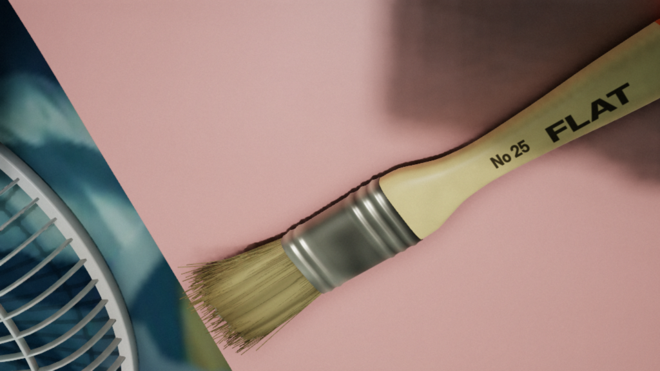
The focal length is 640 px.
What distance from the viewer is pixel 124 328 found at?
29.3 centimetres

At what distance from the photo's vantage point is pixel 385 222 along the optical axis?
0.692 feet

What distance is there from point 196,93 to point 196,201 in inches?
1.63

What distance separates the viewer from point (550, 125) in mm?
189

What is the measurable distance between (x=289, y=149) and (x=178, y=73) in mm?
44

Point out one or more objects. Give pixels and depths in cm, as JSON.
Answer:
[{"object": "paint brush", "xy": [295, 268], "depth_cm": 22.5}]

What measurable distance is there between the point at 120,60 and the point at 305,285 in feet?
0.33

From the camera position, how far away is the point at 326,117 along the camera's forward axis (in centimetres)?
21.1

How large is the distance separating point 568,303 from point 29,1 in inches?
8.28

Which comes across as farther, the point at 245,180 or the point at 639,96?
the point at 245,180

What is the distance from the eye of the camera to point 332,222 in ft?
0.70

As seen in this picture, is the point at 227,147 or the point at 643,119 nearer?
the point at 643,119

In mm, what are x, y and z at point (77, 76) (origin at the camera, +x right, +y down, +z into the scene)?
(-86, -37, 219)

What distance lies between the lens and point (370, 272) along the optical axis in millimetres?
236

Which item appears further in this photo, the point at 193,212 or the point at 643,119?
the point at 193,212

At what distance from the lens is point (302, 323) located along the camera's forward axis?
0.25m

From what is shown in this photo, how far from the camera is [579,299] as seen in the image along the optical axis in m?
0.23

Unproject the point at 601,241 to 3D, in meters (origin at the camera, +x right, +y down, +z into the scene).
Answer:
(0.091, 0.019, 0.215)
